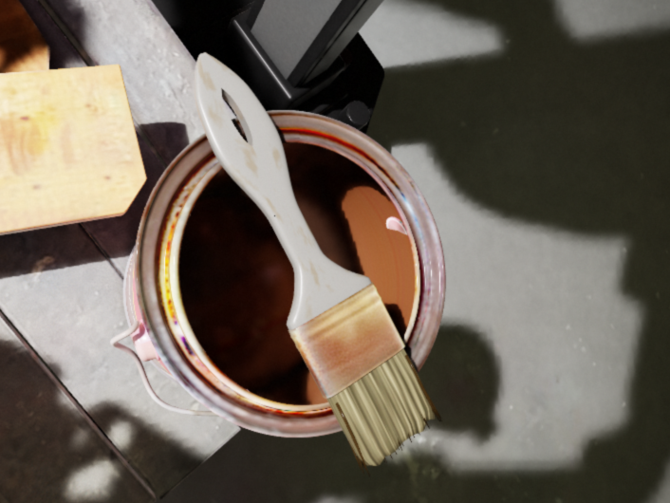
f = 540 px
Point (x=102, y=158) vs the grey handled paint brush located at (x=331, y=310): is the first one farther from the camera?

Yep.

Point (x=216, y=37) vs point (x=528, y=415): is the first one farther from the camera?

Nope.

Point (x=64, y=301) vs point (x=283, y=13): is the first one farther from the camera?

Nope.

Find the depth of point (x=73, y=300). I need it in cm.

About 41.0 centimeters.

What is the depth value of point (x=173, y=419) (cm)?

About 42.5 centimeters.

